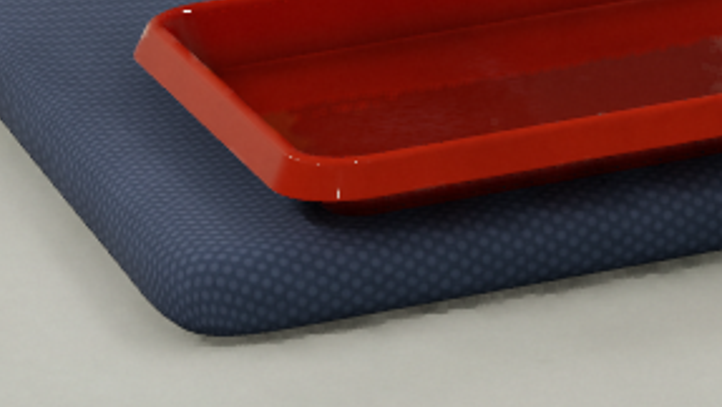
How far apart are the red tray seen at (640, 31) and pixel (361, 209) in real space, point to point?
0.25 m
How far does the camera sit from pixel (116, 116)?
2.42 m
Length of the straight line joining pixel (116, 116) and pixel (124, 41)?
0.11 m
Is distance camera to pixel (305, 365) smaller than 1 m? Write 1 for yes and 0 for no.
0
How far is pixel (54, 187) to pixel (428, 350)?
0.29 m
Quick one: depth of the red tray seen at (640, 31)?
2.46 m
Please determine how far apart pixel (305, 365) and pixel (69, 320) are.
0.12 m
